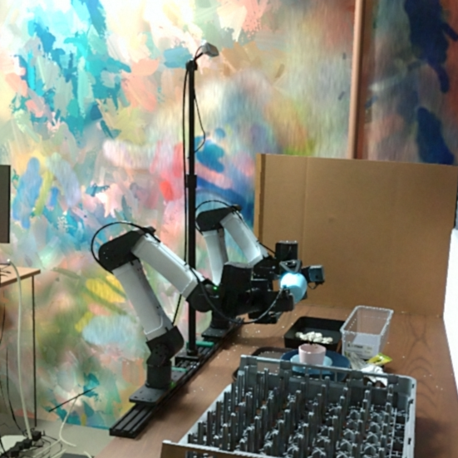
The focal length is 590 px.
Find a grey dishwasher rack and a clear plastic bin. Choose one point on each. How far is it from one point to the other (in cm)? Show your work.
Grey dishwasher rack: pixel (396, 395), depth ≈ 152.1 cm
Clear plastic bin: pixel (359, 337), depth ≈ 183.9 cm
Gap in the image plane ≈ 11.9 cm
Depth gap = 183.9 − 152.1 = 31.8 cm
Total distance = √(gap in the image plane² + depth gap²) = √(11.9² + 31.8²) = 34.0 cm
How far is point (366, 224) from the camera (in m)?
2.407
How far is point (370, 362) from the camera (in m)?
1.809
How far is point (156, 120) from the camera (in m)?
2.591
